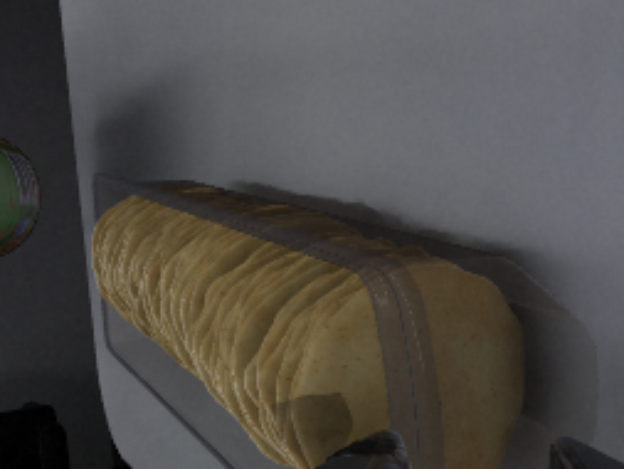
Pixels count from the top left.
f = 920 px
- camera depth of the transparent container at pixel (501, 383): 14.3 cm
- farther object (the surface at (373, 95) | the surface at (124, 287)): The surface at (124, 287)
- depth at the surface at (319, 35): 24.1 cm
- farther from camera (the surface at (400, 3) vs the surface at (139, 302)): The surface at (139, 302)
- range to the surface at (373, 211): 22.3 cm
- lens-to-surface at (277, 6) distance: 26.4 cm
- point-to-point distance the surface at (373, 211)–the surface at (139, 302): 6.8 cm
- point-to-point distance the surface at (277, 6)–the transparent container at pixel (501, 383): 15.5 cm
